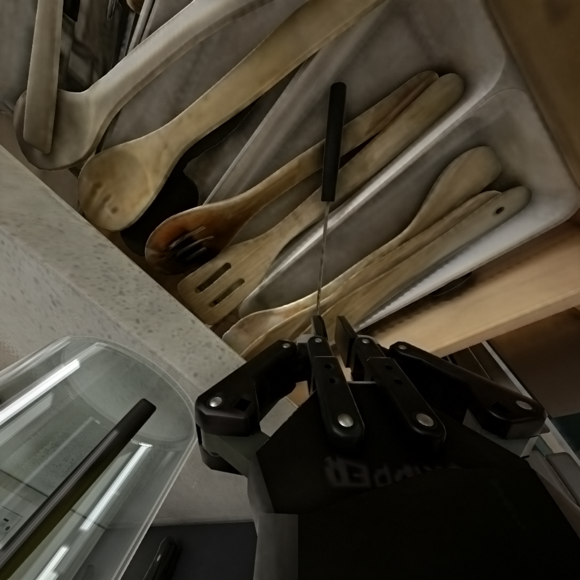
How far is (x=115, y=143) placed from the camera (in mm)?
194

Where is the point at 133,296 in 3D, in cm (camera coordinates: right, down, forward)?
(-9.7, 0.4, 13.5)

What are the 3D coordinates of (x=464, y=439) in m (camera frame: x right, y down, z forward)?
(0.057, 0.049, 0.071)

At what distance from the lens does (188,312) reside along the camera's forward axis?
0.515 feet

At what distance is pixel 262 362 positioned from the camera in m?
0.105

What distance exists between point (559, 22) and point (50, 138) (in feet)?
1.113

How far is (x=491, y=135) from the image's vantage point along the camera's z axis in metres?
0.162

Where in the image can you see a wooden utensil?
[241, 257]

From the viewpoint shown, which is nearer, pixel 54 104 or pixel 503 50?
pixel 503 50

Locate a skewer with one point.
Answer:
(334, 122)

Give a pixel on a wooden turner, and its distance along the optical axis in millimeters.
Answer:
(469, 227), 181 millimeters

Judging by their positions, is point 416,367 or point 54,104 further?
point 54,104

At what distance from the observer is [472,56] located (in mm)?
136

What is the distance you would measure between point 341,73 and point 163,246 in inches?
8.21

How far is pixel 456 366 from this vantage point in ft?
0.341

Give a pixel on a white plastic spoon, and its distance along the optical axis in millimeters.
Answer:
[88, 119], 181 millimeters

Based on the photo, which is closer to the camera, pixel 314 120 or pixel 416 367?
pixel 416 367

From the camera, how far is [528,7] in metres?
0.099

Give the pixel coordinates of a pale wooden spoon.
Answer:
(109, 183)

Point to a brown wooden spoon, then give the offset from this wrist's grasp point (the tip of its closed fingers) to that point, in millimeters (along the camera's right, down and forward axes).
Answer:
(224, 230), offset (-92, -86, 36)

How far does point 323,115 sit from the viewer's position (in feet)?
0.601

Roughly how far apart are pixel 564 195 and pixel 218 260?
27.3 cm

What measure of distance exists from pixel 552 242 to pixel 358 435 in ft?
0.710
